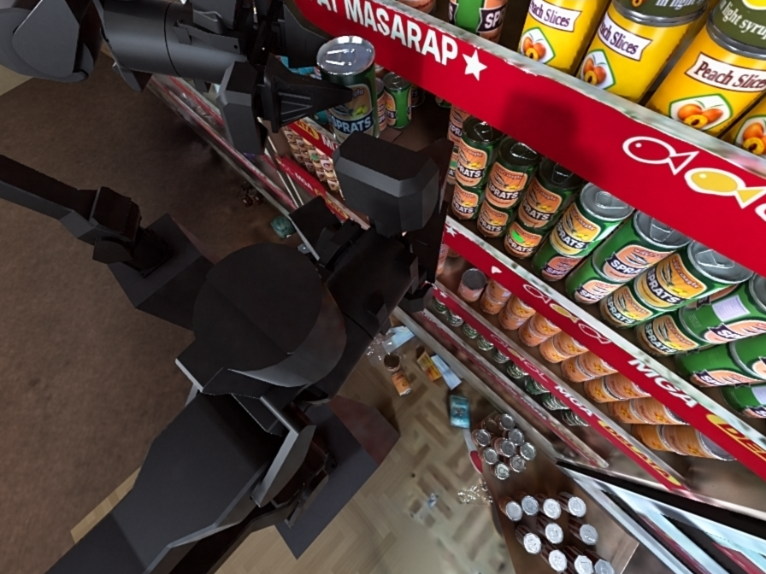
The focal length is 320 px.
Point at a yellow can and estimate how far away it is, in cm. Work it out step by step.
Location: (570, 34)
Edges: (530, 3), (594, 30)
Apparent size = sqrt((594 - 530)^2 + (30 - 3)^2) = 69 px
Real size: about 5.1 cm
Depth = focal length * real size / apparent size = 320 * 5.1 / 69 = 23.7 cm
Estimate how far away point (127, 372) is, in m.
1.474
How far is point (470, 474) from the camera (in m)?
1.173
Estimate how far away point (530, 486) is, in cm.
114.0
